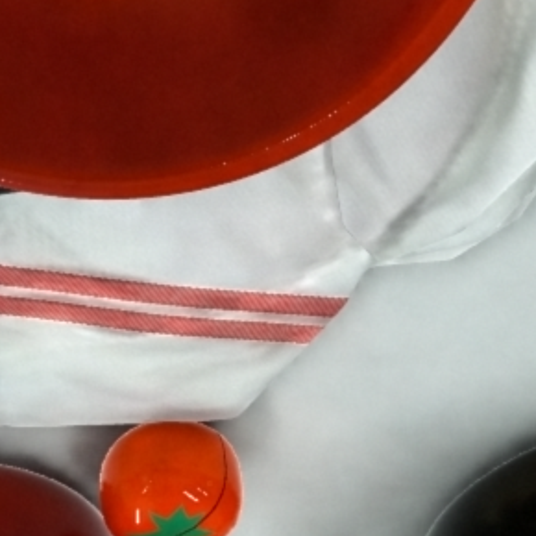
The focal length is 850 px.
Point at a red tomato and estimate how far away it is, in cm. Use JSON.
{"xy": [193, 507], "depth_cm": 32.2}
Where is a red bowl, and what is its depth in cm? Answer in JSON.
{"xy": [37, 522], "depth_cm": 33.7}
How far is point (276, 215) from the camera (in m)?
0.273
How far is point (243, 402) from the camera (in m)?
0.333
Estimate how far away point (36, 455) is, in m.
0.373
